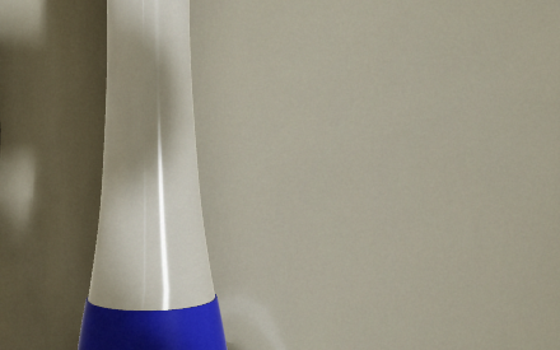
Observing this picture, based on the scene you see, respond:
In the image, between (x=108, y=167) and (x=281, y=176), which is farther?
(x=281, y=176)

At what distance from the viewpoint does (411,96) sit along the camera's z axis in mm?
180

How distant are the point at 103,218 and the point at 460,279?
8.3cm

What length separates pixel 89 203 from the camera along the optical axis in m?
0.189

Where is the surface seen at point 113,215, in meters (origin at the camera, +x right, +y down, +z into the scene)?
(-0.027, 0.007, 0.136)

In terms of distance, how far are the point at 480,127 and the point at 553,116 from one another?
0.014 metres

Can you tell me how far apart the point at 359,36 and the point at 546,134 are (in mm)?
43

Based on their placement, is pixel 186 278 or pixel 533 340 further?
pixel 533 340

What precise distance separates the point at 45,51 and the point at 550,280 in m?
0.118

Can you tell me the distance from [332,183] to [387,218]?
14mm

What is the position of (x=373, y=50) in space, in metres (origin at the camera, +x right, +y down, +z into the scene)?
(0.020, -0.027, 0.180)

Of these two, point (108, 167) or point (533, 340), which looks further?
point (533, 340)

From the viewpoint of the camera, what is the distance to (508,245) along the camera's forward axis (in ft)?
0.589

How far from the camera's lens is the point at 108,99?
0.136 m

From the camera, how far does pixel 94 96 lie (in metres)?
0.185

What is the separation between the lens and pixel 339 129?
18.5cm

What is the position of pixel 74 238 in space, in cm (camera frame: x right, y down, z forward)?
(-4.7, 1.5, 19.0)

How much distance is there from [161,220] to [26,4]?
7.3cm

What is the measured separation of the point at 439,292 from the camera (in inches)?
7.30

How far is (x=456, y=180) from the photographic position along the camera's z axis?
18.1cm

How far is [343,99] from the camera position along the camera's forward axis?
0.601 ft
